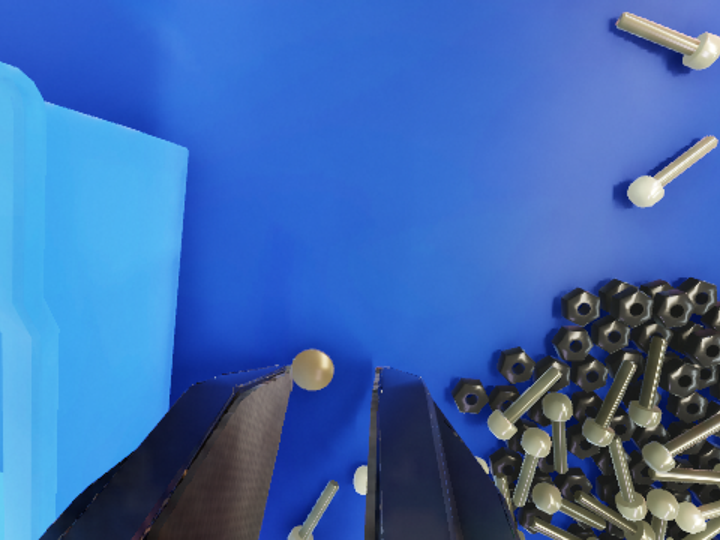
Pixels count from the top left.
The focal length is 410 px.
Between pixel [704, 471] and pixel [402, 438], which is nearer the lens?
=> pixel [402, 438]
Let me know the depth of the round metallic fastener near [321, 368]. Report lengths in cm.
=> approx. 9.5 cm
how much farther is pixel [525, 477] compared to pixel [78, 179]
Report lengths in cm.
=> approx. 3.7 cm
Please tell me the depth of pixel [98, 228] as seen from the camera. Report lengths in cm.
=> approx. 6.2 cm
Depth of the screw near [636, 528] from the viewer in cm?
=> approx. 9.4 cm
What is the distance between the camera and pixel [690, 396] in cm?
=> approx. 9.1 cm
